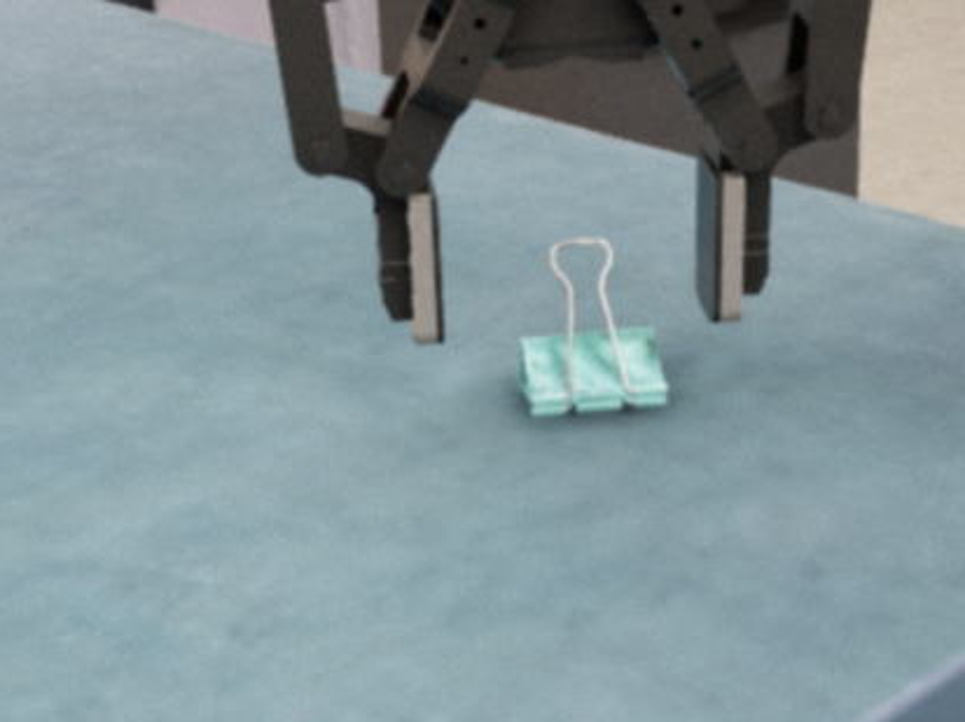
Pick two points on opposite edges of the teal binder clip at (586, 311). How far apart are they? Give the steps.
Physical size ≈ 4.2 cm
Opposite edges: (580, 238), (596, 410)
Size in the image = √((596 − 580)² + (410 − 238)²) = 173 px
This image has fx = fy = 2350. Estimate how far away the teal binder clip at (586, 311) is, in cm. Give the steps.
Depth = focal length × physical size ÷ size in the image = 2350 × 4.2 ÷ 173 = 57.1 cm
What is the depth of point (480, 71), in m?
0.514
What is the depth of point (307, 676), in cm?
44.9
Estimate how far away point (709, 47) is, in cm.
51.6
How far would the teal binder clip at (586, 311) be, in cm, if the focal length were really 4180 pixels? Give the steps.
Depth = focal length × physical size ÷ size in the image = 4180 × 4.2 ÷ 173 = 101.5 cm
